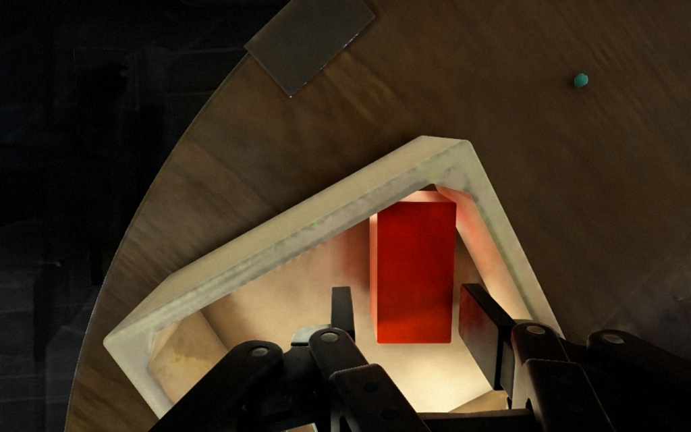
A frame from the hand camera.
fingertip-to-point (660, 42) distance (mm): 157
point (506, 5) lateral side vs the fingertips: right
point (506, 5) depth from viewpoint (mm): 179
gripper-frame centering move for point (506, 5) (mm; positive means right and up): +46, +116
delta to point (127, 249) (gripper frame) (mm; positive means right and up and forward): -118, +13, +36
